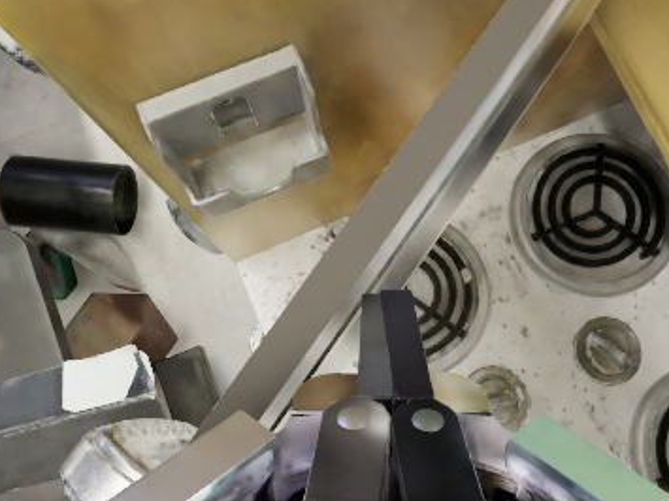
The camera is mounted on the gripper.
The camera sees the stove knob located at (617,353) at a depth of 0.518 m.
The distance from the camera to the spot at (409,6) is 0.302 m.
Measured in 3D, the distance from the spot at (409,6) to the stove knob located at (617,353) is 0.333 m.
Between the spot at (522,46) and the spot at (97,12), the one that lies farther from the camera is the spot at (97,12).
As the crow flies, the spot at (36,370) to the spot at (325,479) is 0.357 m.
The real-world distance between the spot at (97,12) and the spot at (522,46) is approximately 0.141 m.
